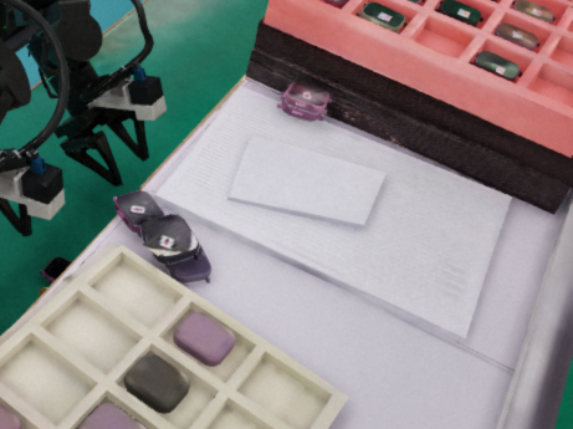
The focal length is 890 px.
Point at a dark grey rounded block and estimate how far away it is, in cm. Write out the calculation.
Position in the image: (151, 379)
Edges: (133, 366), (181, 400)
Span in pixels = √((181 − 133)² + (400 − 366)²) = 59 px
Real span ≈ 4.5 cm
Depth = focal length × real span / span in pixels = 890 × 4.5 / 59 = 67.9 cm
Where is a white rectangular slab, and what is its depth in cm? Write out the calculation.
Position in the image: (293, 170)
Edges: (238, 167), (372, 204)
Span in pixels = √((372 − 238)² + (204 − 167)²) = 139 px
Real span ≈ 13.5 cm
Depth = focal length × real span / span in pixels = 890 × 13.5 / 139 = 86.4 cm
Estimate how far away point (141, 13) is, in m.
1.03
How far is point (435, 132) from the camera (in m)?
0.93
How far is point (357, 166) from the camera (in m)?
0.90
